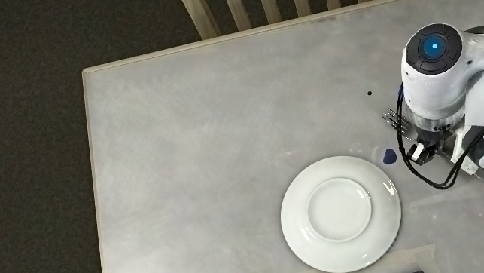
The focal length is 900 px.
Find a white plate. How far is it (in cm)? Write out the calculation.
Pixel: (350, 202)
Endpoints: (280, 214), (401, 214)
Apparent size = 401 - 280 = 121 px
Physical size: about 19.6 cm
Distance from the camera = focal length * physical size / apparent size = 900 * 19.6 / 121 = 145.8 cm
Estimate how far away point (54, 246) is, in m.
2.40
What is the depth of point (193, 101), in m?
1.57
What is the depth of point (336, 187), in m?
1.46
